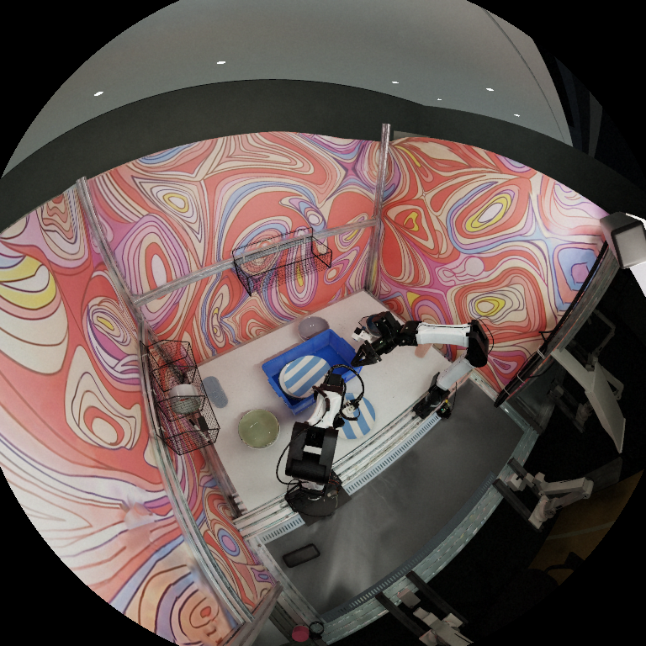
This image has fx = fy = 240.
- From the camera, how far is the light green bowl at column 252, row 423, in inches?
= 34.0
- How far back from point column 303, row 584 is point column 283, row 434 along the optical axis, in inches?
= 15.7
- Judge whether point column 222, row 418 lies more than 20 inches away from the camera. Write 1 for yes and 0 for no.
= 1
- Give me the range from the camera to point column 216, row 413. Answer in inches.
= 35.4
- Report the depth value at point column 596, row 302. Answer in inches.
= 17.7
